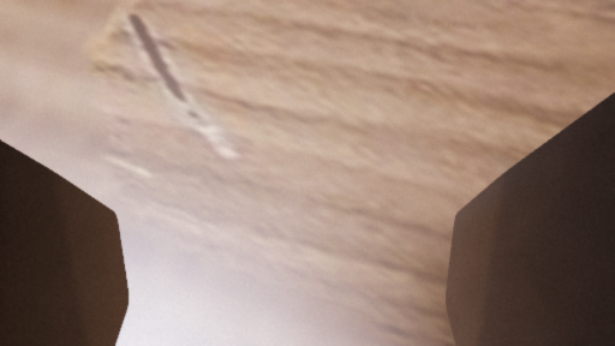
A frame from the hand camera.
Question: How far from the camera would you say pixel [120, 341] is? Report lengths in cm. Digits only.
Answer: 13.7

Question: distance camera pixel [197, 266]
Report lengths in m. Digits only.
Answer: 0.138

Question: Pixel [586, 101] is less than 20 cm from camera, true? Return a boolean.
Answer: true

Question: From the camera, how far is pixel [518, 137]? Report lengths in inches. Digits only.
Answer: 5.3

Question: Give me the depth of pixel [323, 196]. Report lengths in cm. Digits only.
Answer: 13.8

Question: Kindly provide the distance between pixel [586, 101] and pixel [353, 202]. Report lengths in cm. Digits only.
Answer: 4.7

